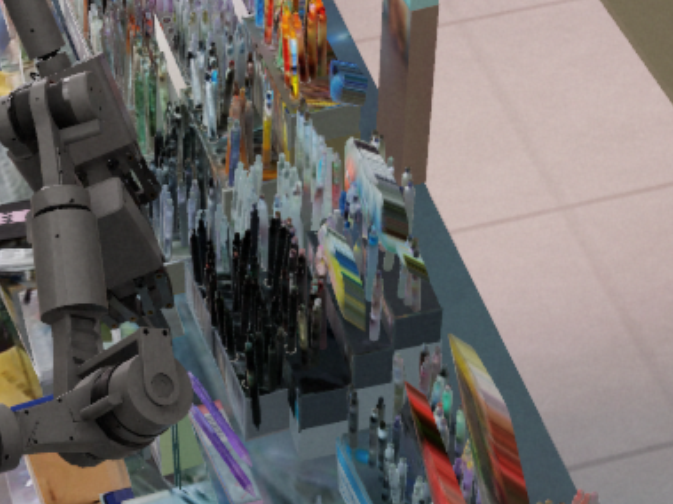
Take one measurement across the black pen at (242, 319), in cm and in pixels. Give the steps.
Physical size ≈ 25.6 cm
Opposite edges: (197, 211), (288, 429)
Size in pixels = √((288 - 197)² + (429 - 211)²) = 236 px
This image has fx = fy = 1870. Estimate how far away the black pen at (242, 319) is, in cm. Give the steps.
Distance from the camera = focal length × physical size / size in pixels = 1870 × 25.6 / 236 = 202.8 cm
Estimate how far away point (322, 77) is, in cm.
207.7
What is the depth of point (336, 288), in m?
1.907
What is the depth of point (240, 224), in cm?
204.7
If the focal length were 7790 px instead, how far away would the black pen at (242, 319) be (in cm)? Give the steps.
Distance from the camera = focal length × physical size / size in pixels = 7790 × 25.6 / 236 = 845.0 cm
